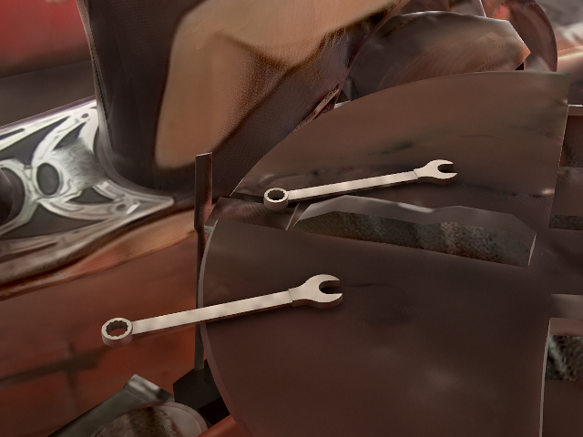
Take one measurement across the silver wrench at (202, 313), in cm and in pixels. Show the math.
Real size ≈ 15.5 cm
Opposite edges: (101, 333), (321, 291)
Size in pixels = √((321 - 101)² + (333 - 291)²) = 224 px
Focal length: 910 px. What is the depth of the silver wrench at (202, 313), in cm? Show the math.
Distance from the camera = focal length × real size / size in pixels = 910 × 15.5 / 224 = 63.0 cm
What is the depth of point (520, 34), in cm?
169.3
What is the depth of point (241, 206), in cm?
73.9
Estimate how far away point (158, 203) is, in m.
1.447
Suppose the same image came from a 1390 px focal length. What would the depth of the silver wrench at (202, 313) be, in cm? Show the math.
Distance from the camera = focal length × real size / size in pixels = 1390 × 15.5 / 224 = 96.2 cm
